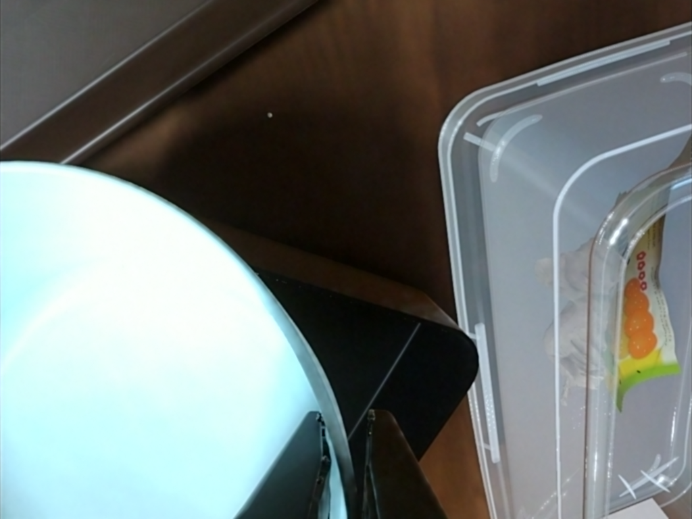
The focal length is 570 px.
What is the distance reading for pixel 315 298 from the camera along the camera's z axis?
0.823 feet

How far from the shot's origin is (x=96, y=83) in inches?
7.29

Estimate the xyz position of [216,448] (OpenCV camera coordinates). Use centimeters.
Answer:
(-2.9, 4.2, 12.7)

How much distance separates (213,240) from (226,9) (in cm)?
12.5

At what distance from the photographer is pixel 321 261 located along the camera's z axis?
23.2 centimetres

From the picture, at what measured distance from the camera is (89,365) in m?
0.135

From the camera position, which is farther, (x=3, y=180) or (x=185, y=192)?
(x=185, y=192)

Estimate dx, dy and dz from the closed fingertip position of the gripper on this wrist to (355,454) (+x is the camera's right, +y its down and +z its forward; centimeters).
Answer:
(0.5, 6.8, 19.7)

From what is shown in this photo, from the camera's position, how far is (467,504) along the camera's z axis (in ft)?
1.182

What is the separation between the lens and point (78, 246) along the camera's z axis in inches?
4.85

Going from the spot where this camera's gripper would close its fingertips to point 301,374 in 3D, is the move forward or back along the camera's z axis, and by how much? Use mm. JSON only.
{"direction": "forward", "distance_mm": 28}

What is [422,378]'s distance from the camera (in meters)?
0.264

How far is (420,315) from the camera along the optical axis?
0.219m

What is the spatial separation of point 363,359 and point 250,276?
20.0cm

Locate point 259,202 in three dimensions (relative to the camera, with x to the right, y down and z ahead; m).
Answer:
(-0.034, -0.023, 0.224)

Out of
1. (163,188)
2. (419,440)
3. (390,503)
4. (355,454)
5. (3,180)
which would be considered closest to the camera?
(390,503)

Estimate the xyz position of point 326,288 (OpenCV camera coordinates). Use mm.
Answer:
(-7, 10, 200)

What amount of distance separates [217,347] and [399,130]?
128 millimetres

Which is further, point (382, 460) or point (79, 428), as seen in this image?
point (79, 428)

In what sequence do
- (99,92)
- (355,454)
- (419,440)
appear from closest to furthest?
(99,92) < (419,440) < (355,454)

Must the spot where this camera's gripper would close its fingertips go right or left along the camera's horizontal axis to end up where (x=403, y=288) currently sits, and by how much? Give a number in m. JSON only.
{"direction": "right", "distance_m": 0.026}

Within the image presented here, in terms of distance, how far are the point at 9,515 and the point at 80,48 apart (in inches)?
5.33

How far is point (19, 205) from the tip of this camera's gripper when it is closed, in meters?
0.073

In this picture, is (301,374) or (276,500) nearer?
(276,500)

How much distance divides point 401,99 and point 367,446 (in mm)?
158

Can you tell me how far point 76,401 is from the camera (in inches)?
5.32

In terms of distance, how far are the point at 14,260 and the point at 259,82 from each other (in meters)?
0.109
